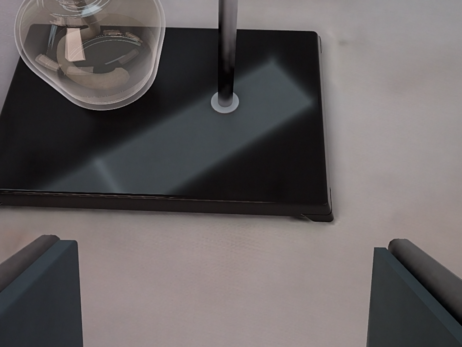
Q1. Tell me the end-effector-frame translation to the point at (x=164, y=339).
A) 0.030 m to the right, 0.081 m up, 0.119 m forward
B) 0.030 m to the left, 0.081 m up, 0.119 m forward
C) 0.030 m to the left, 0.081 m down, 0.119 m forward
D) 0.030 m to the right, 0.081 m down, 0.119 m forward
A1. C

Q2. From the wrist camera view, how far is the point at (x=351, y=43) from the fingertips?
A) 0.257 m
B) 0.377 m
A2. A

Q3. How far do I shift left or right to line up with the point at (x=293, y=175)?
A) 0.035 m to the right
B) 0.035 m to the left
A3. A

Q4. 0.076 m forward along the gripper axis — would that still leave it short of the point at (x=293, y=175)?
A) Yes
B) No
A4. A

